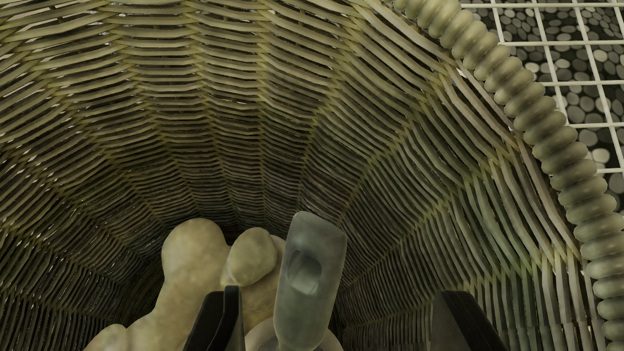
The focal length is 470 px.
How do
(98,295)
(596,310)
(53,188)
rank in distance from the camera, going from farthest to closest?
(98,295) → (53,188) → (596,310)

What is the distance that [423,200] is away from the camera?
0.204 metres

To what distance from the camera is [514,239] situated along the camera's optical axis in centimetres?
15.5

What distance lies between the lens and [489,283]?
0.176 m

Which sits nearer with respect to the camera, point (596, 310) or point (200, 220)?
point (596, 310)

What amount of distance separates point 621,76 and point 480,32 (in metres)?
0.396

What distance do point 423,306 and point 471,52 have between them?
136 millimetres

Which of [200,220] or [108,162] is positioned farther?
[200,220]

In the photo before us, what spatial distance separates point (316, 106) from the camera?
0.219 metres

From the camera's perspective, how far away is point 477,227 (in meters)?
0.174

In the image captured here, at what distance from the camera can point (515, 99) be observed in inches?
5.32

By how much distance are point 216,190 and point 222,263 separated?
0.174 ft

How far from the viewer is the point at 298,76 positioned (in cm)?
20.4

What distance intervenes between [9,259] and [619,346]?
27.8 cm

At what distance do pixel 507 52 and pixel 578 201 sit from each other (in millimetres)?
47

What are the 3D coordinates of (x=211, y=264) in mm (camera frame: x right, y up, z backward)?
(-65, -58, -305)

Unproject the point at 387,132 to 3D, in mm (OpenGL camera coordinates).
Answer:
(32, 18, -199)

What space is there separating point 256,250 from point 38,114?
0.131 metres

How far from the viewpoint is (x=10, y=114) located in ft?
0.691

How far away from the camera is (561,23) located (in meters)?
0.476

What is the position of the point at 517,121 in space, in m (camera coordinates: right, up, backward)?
(0.059, 0.015, -0.137)

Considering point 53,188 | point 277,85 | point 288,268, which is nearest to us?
point 288,268

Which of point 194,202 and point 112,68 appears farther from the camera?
point 194,202
